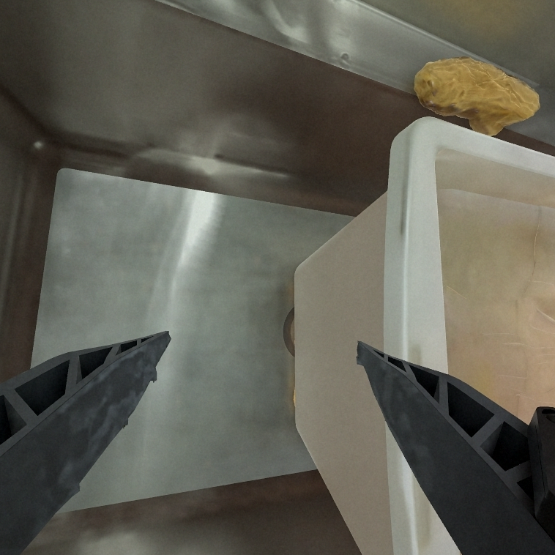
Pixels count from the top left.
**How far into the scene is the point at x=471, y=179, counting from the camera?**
about 8.2 inches

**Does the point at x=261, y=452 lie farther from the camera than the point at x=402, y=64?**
yes

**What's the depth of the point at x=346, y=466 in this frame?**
about 10.3 inches

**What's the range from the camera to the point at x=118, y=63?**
about 9.2 inches

